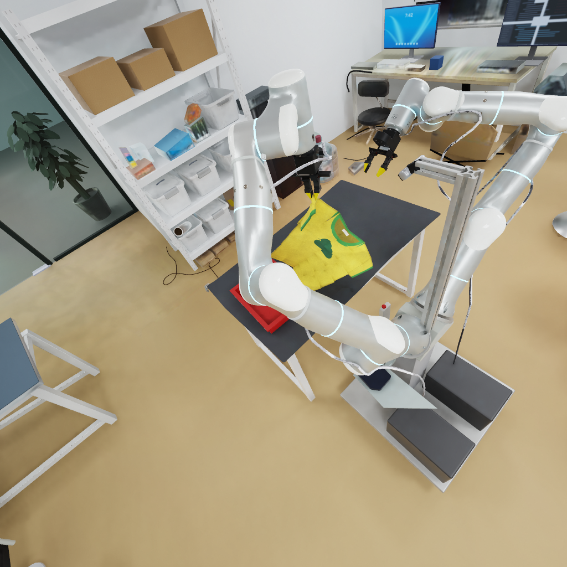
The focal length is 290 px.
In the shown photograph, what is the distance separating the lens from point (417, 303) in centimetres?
122.3

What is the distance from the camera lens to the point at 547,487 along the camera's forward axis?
134.5 centimetres

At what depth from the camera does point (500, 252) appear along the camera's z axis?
2.195 m

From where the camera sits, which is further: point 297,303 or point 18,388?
point 18,388

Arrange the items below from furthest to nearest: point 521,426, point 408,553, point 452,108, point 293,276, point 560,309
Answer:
point 560,309, point 521,426, point 408,553, point 452,108, point 293,276

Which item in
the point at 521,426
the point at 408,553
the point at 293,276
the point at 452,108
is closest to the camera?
the point at 293,276

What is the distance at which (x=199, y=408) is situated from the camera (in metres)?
1.990

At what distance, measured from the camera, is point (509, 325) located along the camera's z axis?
1.843m

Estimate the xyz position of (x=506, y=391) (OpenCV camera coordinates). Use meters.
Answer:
(1.051, 0.506, 1.355)

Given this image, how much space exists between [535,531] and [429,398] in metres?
0.637

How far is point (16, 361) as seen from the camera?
170.2cm

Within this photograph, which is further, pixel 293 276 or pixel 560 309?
pixel 560 309

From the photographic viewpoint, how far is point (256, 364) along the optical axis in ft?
6.889

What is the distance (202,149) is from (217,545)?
104.08 inches

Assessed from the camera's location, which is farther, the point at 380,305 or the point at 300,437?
the point at 380,305

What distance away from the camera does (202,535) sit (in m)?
1.543

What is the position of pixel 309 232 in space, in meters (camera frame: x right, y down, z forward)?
(0.107, -0.208, 1.171)

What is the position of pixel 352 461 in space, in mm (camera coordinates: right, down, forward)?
(380, 982, 1590)

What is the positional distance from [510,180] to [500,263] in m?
1.353

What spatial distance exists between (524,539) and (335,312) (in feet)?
4.903

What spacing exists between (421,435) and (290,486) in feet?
2.540

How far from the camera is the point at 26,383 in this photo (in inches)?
61.92

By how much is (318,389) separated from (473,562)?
1.009 metres
